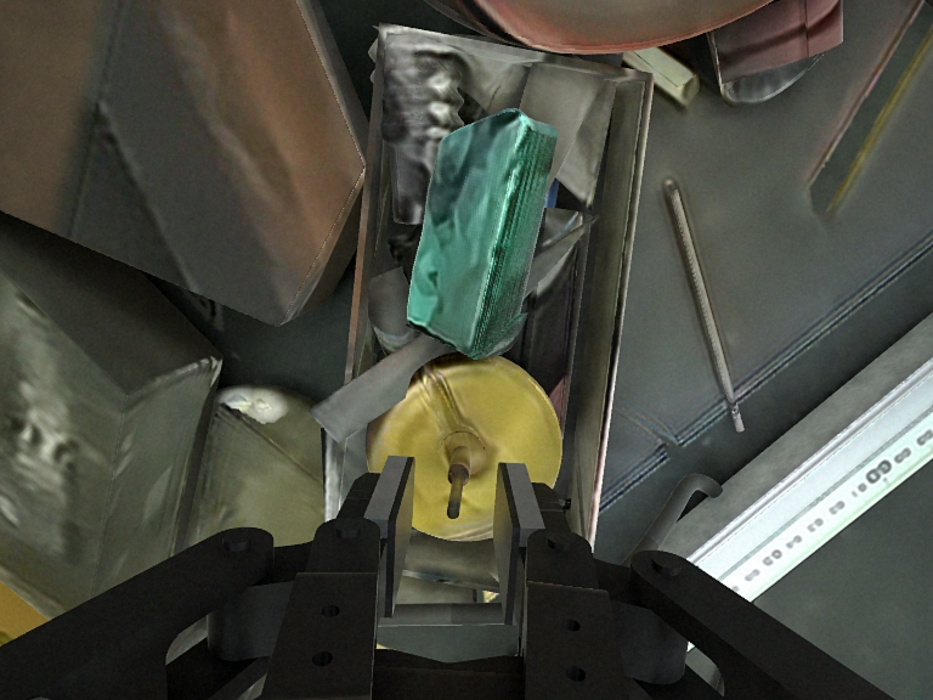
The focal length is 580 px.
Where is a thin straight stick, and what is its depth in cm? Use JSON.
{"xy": [728, 393], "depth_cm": 22.8}
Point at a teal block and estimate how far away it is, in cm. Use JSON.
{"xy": [471, 162], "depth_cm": 14.6}
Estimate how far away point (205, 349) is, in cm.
21.2
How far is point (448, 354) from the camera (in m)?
0.17
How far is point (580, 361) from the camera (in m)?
0.20
